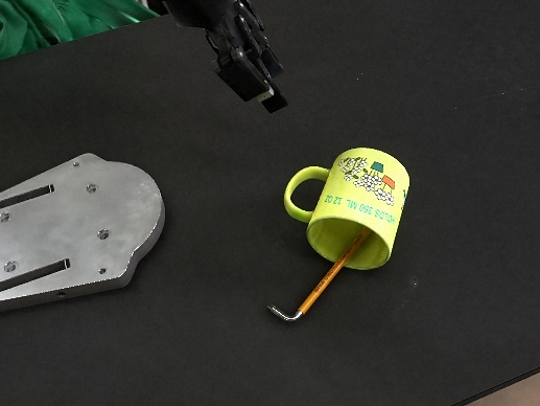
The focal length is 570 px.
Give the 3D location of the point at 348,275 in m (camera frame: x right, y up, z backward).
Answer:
(0.082, -0.076, -0.593)

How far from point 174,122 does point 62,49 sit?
9.97 inches

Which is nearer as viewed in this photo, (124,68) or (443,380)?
(443,380)

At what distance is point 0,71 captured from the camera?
0.838 m

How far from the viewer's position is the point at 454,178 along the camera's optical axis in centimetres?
66.4

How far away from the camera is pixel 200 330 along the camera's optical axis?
56.6 cm

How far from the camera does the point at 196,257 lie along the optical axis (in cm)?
61.8

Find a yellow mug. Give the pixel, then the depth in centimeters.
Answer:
(348,209), 53.9 centimeters

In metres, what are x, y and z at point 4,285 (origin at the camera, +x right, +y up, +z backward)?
(-0.277, -0.086, -0.595)

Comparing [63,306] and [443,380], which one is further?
[63,306]

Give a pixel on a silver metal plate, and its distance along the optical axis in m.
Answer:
(49, 218), 0.637 m

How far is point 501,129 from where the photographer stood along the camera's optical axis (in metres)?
0.707

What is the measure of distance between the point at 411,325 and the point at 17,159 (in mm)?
520

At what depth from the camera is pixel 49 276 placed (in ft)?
1.935

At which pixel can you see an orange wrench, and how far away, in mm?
[321,288], 575 mm

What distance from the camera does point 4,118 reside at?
77.4 cm

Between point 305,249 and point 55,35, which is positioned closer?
point 305,249

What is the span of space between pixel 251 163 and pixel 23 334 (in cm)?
31.3

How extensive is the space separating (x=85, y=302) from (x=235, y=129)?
286 millimetres

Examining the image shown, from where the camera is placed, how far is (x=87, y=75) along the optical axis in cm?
82.0
